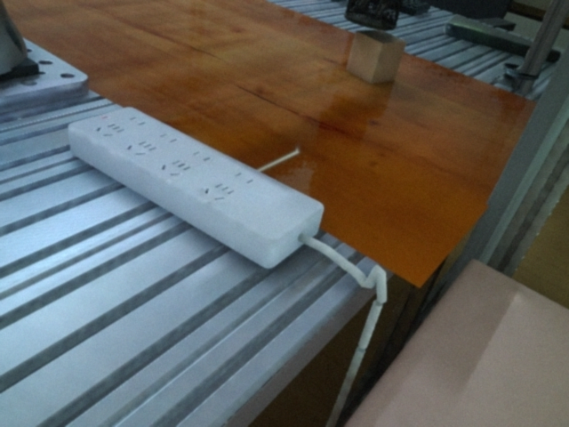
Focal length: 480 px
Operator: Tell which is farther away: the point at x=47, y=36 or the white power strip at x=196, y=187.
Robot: The point at x=47, y=36.
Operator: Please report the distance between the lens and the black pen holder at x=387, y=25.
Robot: 712 millimetres.
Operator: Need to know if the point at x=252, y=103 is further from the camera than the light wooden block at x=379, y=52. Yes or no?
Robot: No.
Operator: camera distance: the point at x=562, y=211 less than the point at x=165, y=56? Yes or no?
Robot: No.
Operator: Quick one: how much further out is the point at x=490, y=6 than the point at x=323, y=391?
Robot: 683 millimetres.
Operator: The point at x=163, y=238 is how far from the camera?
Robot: 394 millimetres.
